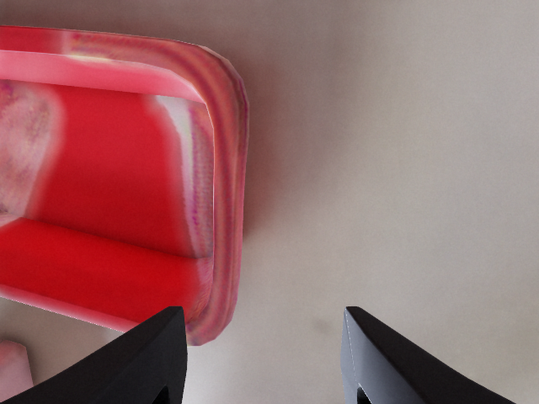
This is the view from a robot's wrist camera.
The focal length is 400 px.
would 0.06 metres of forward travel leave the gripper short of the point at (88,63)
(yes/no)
Yes.
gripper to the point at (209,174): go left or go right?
Easy: left.
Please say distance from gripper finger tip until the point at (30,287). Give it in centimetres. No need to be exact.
18 centimetres.
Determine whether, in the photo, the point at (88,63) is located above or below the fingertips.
In the photo, the point at (88,63) is above the fingertips.
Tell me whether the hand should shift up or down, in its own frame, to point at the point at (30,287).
It's down.
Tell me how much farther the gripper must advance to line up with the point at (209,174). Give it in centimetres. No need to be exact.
Approx. 14 centimetres.
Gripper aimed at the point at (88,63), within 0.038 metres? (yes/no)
No.
